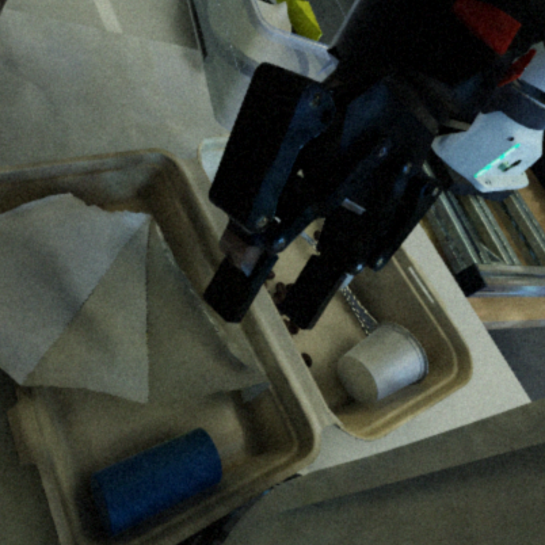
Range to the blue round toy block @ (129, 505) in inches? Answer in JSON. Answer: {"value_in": 8.7}
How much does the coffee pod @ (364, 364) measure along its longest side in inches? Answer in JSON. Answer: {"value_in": 2.4}
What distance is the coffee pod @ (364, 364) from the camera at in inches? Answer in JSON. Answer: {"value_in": 12.6}
